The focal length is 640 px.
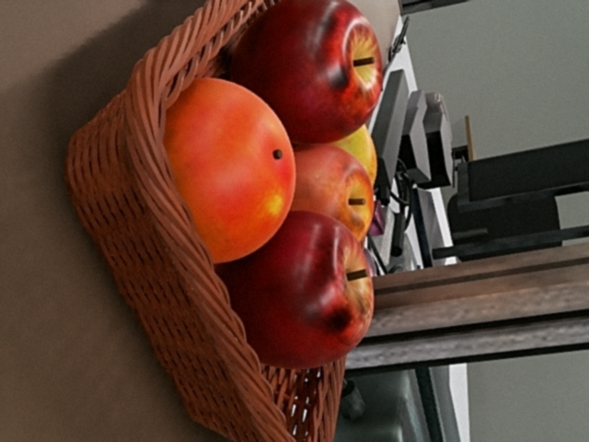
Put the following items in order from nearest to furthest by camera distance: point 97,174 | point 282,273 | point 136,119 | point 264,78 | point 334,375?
1. point 136,119
2. point 97,174
3. point 282,273
4. point 334,375
5. point 264,78

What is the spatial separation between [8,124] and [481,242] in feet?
3.13

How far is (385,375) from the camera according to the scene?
1.567ft

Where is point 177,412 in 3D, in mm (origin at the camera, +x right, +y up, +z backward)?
(-50, -81, -270)

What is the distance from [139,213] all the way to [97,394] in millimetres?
69

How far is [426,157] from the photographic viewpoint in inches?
42.23

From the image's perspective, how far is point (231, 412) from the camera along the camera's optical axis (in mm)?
250

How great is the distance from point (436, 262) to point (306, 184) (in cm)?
83.2

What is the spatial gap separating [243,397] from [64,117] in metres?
0.12

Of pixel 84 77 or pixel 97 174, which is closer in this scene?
pixel 97 174

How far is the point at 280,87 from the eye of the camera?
333 millimetres

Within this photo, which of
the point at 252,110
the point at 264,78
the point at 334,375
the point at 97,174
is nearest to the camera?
the point at 97,174

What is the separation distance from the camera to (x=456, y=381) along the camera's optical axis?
125.2 centimetres

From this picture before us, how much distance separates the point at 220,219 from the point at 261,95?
0.13 m

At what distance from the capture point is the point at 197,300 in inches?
7.92

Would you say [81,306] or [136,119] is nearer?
[136,119]

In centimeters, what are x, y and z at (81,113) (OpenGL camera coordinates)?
(-8.1, 4.1, -24.2)

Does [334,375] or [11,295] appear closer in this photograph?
[11,295]

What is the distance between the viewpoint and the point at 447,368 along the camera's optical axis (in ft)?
3.36

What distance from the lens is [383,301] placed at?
37.0 centimetres

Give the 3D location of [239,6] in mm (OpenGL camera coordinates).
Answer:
(-23, 92, -273)

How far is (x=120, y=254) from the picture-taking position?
22.9 cm
